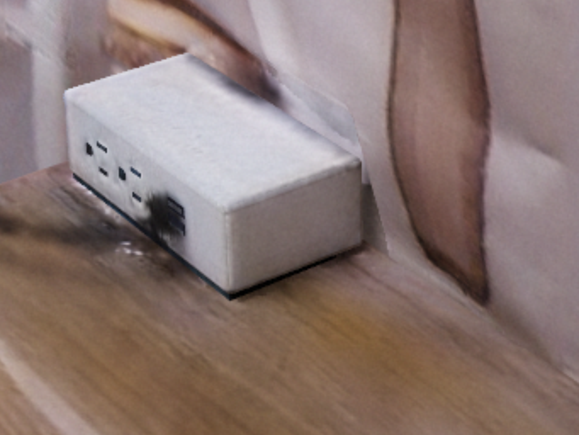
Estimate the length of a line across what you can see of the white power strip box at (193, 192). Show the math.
True span: about 8.4 cm
Edge pixels: (154, 242), (266, 100)
Span in pixels = sqrt((266 - 154)^2 + (242 - 100)^2) = 181 px
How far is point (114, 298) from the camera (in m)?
0.837
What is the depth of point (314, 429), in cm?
74.2
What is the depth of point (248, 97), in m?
0.898
